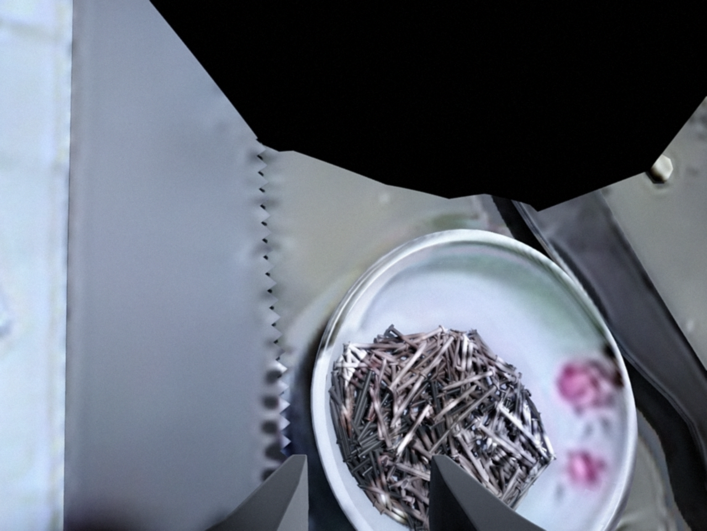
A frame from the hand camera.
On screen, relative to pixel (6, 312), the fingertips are lower.
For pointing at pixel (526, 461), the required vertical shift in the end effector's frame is down.
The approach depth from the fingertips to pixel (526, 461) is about 8 cm.
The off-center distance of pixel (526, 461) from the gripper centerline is 5 cm to the right.
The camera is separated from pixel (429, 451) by 20 cm.
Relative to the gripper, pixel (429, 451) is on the right.
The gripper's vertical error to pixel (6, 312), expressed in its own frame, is 1 cm up.
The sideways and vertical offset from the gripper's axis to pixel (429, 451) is 2 cm to the right and 4 cm down.
